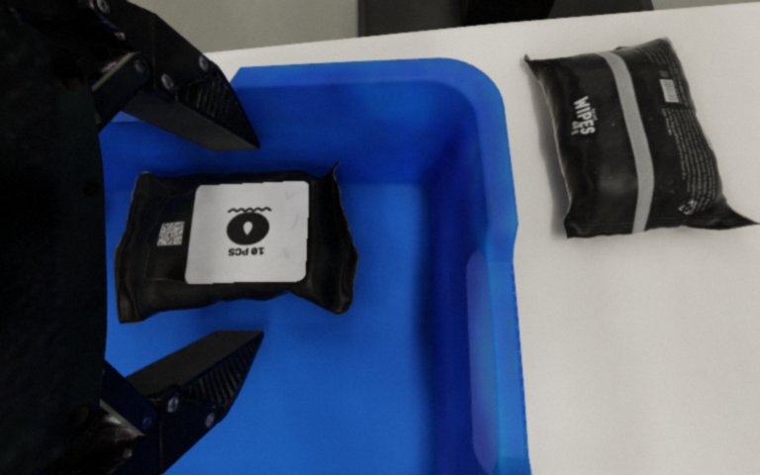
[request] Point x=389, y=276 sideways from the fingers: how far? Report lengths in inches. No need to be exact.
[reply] right 3
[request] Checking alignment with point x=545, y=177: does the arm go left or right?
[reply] right
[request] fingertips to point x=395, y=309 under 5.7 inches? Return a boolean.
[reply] True
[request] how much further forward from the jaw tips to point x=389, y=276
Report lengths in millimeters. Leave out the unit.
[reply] 11
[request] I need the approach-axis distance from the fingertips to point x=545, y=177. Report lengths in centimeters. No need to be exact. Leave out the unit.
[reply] 3
